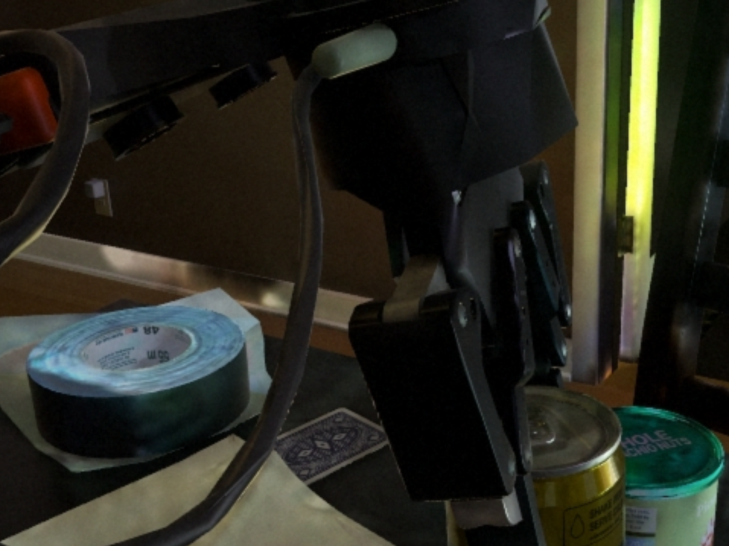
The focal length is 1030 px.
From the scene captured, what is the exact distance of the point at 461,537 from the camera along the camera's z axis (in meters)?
0.316

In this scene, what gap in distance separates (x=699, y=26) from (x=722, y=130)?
10.8cm

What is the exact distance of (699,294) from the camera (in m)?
1.072

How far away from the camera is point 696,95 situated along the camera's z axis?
1.043m

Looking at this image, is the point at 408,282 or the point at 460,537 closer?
the point at 408,282

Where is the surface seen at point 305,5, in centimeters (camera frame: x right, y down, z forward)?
(-1.6, -7.0, 27.0)

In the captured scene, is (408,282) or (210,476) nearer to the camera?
(408,282)

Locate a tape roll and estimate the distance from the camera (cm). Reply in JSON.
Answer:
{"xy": [181, 377], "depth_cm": 70.2}

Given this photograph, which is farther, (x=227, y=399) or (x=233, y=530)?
(x=227, y=399)

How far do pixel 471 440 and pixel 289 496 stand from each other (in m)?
0.403

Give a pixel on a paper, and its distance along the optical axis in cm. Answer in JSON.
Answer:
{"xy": [0, 349], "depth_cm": 85.1}

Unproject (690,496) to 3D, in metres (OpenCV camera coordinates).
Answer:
(0.169, 0.116, 0.528)

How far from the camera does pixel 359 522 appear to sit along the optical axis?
618 mm

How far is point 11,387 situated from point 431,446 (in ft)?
1.985

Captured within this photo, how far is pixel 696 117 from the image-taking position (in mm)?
1045

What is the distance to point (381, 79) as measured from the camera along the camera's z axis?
256mm

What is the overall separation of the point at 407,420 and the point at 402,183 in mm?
60

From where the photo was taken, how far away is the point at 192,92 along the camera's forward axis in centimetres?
32.0

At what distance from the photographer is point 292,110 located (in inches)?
8.21
